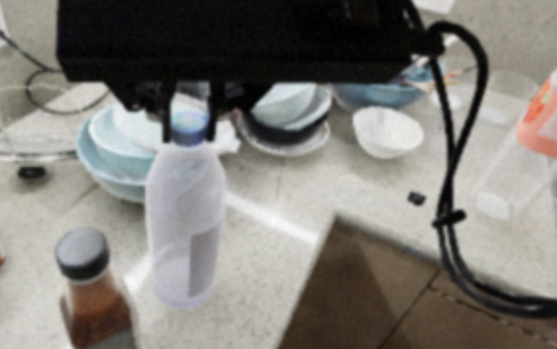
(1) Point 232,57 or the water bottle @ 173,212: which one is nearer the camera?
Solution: point 232,57
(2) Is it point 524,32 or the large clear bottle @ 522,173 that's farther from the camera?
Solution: point 524,32
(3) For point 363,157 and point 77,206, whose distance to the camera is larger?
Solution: point 363,157
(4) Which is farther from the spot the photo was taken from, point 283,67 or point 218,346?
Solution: point 218,346
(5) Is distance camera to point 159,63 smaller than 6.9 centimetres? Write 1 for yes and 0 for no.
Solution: 0
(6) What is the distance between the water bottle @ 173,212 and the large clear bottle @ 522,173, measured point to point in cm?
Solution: 55.5
